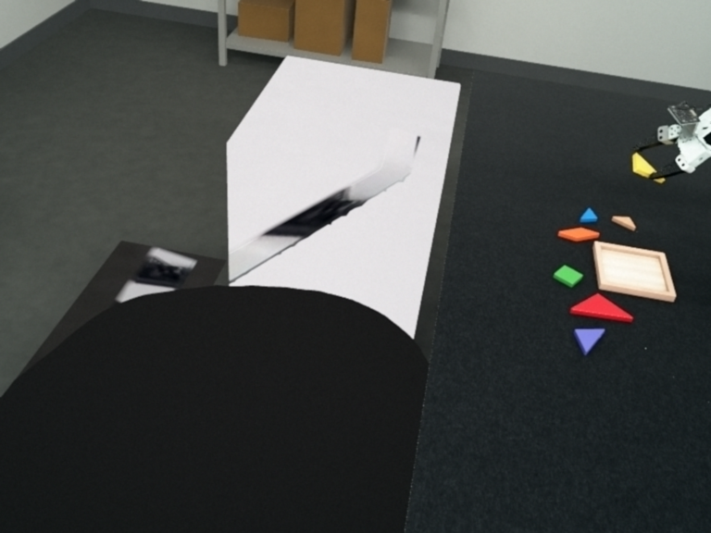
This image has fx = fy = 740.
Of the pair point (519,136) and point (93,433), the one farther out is point (519,136).
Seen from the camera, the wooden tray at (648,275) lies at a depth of 126.6 cm.
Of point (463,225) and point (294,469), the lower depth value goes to point (294,469).
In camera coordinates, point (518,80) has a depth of 188.2 cm.
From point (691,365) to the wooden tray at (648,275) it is 21.1 cm.
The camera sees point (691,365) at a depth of 110.2 cm.
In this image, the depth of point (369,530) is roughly 103.8 cm.
